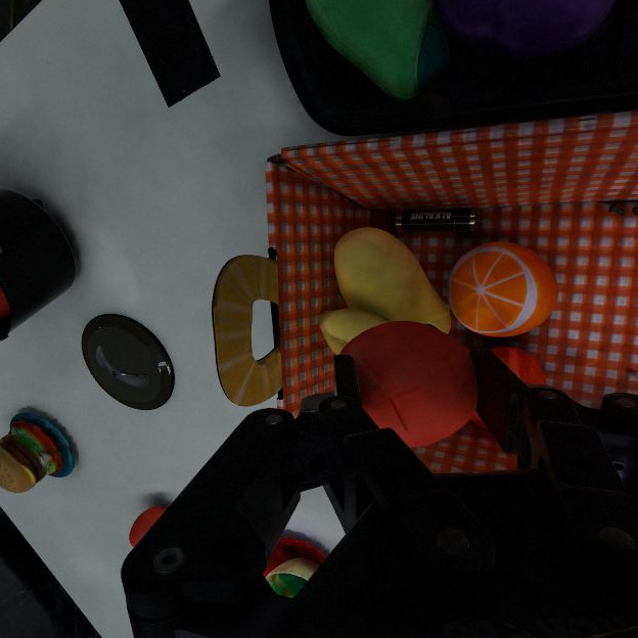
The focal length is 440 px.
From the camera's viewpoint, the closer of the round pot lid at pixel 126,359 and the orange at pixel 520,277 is the orange.
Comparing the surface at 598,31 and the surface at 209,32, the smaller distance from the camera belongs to the surface at 598,31.
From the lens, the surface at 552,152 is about 0.184 metres away.
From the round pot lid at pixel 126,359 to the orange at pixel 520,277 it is 0.366 metres.
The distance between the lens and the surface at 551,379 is 0.268 metres.
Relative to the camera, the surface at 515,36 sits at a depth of 0.197 metres.
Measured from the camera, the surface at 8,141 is 0.386 metres away.
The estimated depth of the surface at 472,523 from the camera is 0.072 metres.
